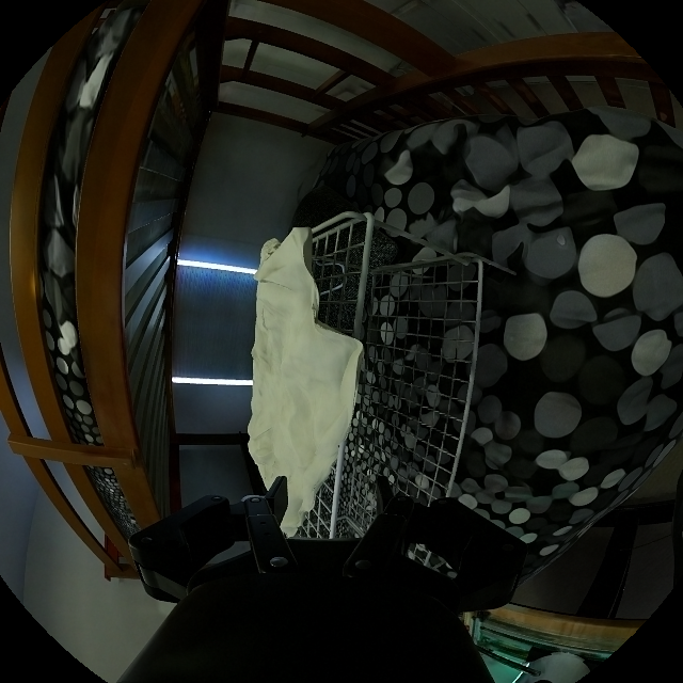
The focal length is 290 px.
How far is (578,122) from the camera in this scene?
0.238 metres

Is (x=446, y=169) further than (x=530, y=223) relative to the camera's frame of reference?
Yes

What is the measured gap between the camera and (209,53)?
1.396 ft

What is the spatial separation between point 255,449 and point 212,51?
962 mm

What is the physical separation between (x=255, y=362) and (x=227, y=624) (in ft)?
1.356

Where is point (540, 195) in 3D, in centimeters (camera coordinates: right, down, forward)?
(33.0, -24.1, 34.8)

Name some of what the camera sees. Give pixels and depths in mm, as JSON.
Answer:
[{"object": "white wire shelf rack", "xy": [480, 268], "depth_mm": 340}, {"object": "white sheet", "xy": [324, 381], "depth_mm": 249}]

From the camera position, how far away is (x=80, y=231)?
11.72 inches

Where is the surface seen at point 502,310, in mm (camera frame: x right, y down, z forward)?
(289, -57, 455)

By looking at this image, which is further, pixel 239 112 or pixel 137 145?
pixel 239 112

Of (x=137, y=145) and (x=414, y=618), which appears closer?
(x=414, y=618)

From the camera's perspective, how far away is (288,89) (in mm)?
785

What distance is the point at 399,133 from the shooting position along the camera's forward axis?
0.646 m

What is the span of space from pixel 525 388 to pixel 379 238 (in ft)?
1.648

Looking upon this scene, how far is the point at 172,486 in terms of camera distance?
4.528ft

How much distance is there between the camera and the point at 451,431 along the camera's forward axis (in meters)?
0.535

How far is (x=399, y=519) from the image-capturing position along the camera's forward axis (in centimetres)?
9.4

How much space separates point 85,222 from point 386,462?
34.87 inches
